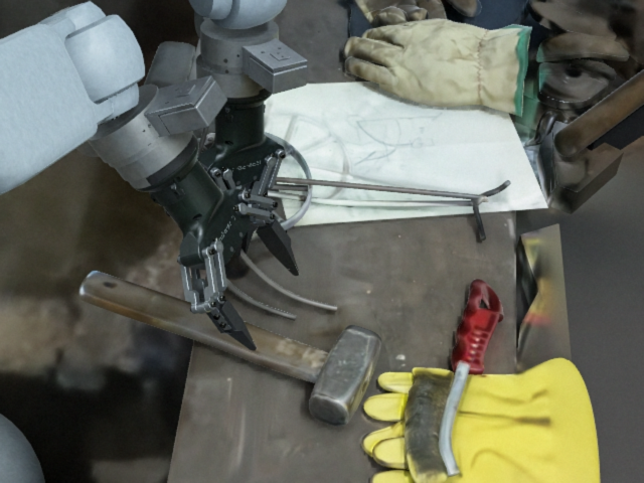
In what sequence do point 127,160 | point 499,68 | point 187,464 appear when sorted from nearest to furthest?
point 127,160 < point 187,464 < point 499,68

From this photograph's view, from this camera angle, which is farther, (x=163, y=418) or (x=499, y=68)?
(x=163, y=418)

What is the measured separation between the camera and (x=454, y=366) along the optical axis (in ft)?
4.648

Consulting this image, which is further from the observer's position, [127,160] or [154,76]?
[154,76]

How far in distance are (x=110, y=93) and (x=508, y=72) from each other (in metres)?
0.638

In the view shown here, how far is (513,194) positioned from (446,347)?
0.244 meters

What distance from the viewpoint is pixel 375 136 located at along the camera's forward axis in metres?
1.656

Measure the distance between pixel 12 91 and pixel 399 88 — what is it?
0.751 meters

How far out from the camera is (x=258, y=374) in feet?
4.602

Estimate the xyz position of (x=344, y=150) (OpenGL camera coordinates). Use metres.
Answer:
(0.026, 0.105, -1.635)

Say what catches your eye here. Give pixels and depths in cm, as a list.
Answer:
- tan leather glove (423, 75): 167.2 cm
- curved metal rod (318, 305): 145.6 cm
- wire brush (432, 420): 135.0 cm
- curved grey rod (279, 312): 145.1 cm
- hammer (350, 361): 137.1 cm
- metal wheel (302, 210): 153.5 cm

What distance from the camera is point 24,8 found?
10.424 ft

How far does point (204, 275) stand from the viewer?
2691 millimetres

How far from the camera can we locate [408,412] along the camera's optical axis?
4.456 feet

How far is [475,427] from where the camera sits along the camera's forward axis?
136.2 cm

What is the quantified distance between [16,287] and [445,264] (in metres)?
1.302

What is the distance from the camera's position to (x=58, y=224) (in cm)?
274.4

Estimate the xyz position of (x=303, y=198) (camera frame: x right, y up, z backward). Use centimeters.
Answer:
(-2.0, 4.7, -156.6)
